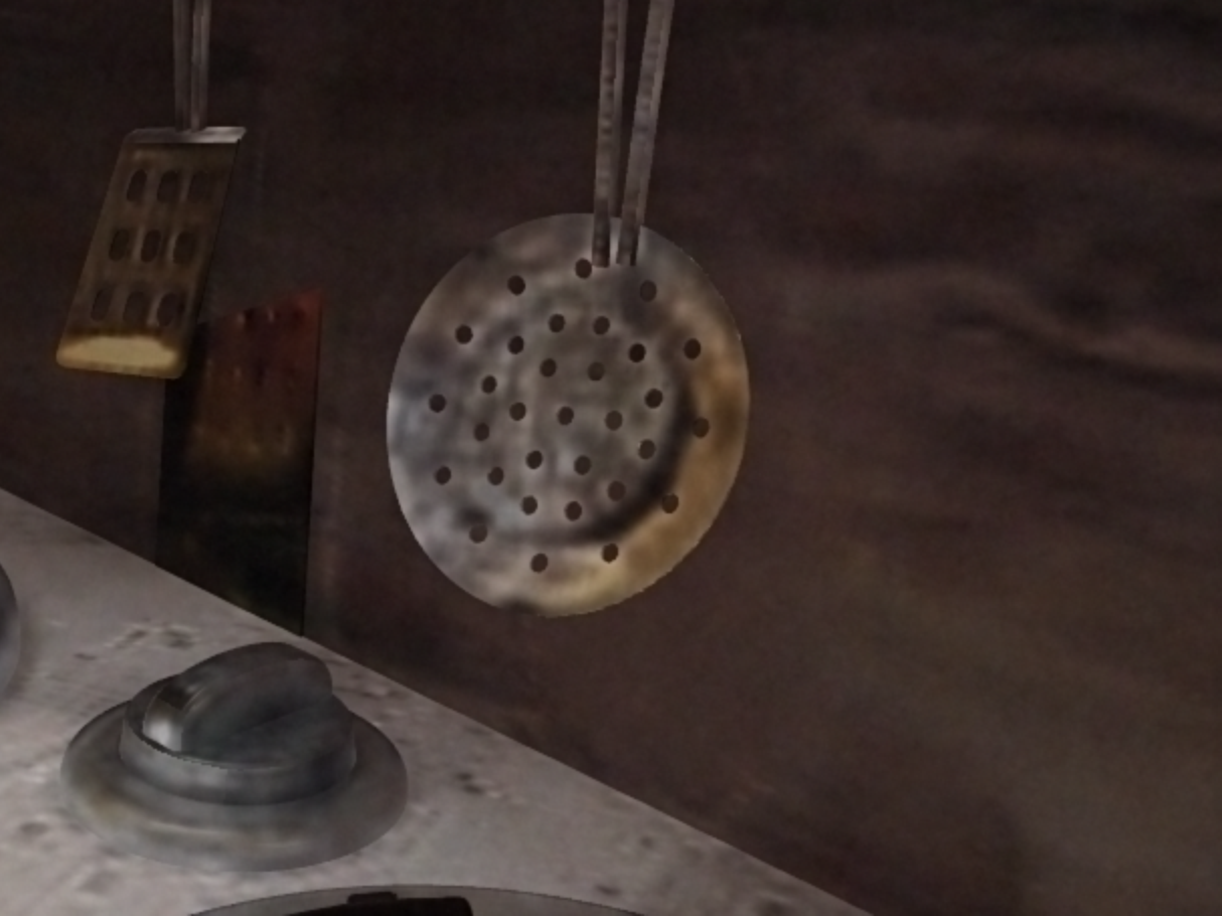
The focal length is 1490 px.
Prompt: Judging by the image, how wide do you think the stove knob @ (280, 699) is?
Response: 2.5 cm

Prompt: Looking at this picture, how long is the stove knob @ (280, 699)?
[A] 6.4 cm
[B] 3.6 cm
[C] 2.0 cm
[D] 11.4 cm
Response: [B] 3.6 cm

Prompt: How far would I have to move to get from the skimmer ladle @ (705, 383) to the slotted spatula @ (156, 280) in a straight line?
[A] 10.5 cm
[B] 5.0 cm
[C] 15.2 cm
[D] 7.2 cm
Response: [A] 10.5 cm

